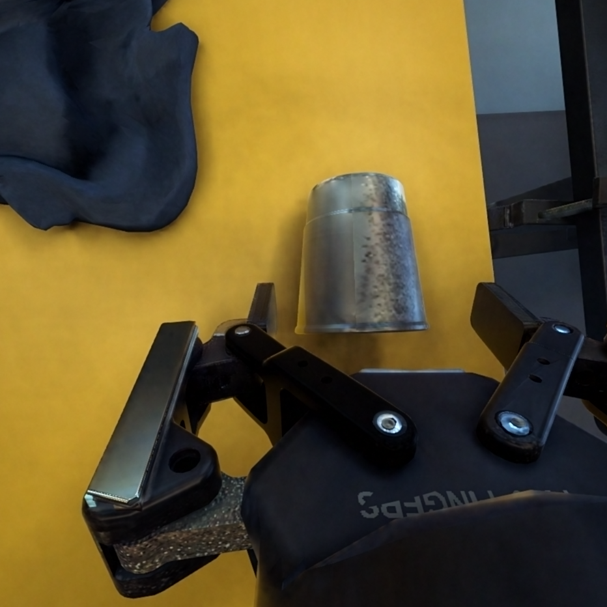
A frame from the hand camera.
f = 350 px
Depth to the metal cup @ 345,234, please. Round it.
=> 0.15 m
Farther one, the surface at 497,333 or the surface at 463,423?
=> the surface at 497,333
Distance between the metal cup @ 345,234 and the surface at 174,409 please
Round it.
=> 0.10 m
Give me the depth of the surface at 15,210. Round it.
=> 0.15 m
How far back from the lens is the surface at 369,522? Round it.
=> 0.06 m
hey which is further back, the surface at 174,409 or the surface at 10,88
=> the surface at 10,88
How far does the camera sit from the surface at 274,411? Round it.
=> 0.10 m
